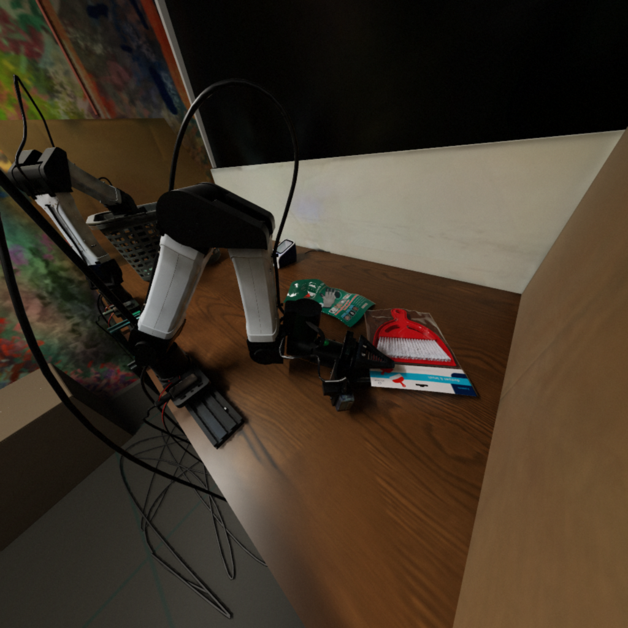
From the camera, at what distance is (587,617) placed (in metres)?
0.11

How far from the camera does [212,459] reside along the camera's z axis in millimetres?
358

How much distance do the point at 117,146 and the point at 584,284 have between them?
1679 millimetres

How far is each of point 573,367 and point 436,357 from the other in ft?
0.77

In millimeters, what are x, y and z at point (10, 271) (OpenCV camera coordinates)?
(-271, -38, 186)

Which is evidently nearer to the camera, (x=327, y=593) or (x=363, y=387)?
(x=327, y=593)

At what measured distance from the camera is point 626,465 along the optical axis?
0.12 meters

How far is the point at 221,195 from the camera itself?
286 millimetres

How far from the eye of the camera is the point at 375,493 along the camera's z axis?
301 mm

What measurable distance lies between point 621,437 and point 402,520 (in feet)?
0.84

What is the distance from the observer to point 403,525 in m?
0.27

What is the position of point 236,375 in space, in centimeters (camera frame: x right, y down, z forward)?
(-18.4, 14.6, 49.2)

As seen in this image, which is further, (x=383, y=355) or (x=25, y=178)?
(x=25, y=178)

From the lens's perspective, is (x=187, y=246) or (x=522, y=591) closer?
(x=522, y=591)

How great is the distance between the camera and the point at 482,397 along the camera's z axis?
0.39 m

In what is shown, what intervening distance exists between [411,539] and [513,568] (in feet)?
0.41

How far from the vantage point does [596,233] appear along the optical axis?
30.8 cm
